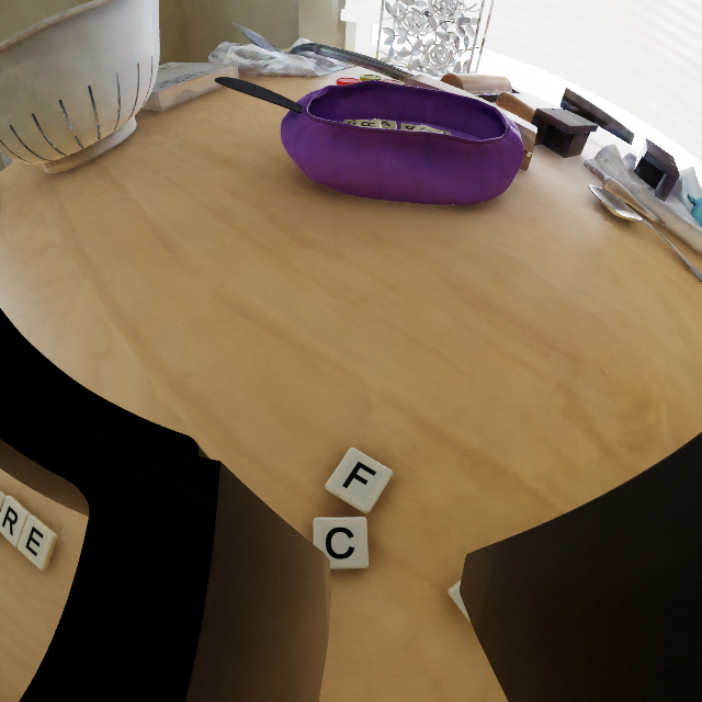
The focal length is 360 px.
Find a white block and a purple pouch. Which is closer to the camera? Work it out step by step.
White block: pixel (365, 479), depth ~ 12.4 cm
Purple pouch: pixel (479, 128), depth ~ 24.8 cm
Depths: 12.4 < 24.8
Answer: white block
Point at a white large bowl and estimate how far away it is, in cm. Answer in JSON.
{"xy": [88, 56], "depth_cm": 16.2}
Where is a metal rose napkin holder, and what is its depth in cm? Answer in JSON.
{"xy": [403, 11], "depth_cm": 34.4}
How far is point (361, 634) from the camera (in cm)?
9.6
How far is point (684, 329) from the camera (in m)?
0.184
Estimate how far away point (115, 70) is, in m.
0.194
